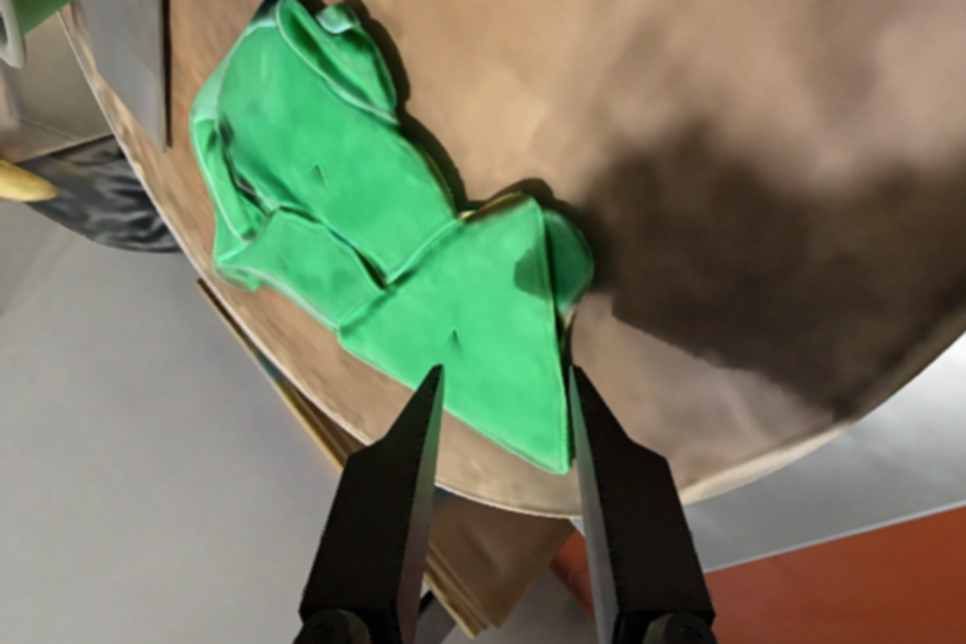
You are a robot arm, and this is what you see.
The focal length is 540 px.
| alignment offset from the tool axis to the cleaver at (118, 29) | left 18.4 cm / up 5.6 cm |
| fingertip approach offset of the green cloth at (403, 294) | 6.0 cm |
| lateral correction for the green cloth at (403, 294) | left |
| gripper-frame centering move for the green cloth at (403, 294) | left 3.7 cm / down 1.7 cm |
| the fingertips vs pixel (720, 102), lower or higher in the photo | lower |
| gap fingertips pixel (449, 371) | 6.8 cm |
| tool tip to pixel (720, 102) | 7.5 cm |
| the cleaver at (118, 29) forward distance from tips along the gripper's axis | 17.8 cm |
